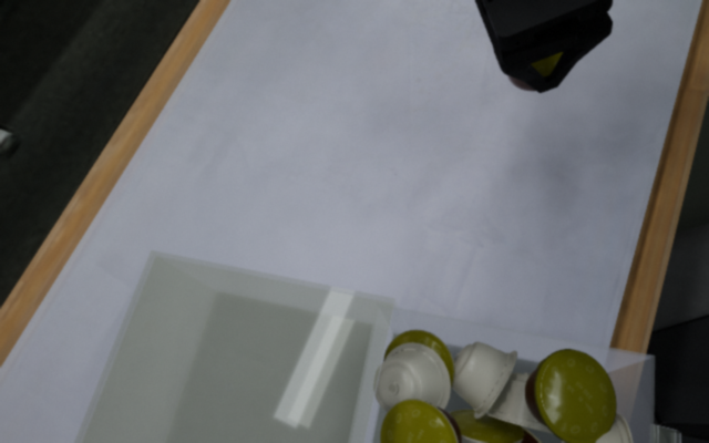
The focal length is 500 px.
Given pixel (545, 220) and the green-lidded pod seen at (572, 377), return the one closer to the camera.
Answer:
The nearer one is the green-lidded pod seen at (572, 377).
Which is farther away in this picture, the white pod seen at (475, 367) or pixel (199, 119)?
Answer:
The more distant is pixel (199, 119).
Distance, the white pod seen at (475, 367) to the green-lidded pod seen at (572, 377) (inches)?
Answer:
It comes to 2.5 inches.
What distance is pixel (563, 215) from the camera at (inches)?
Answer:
Pixel (563, 215) sits about 17.1 inches away.
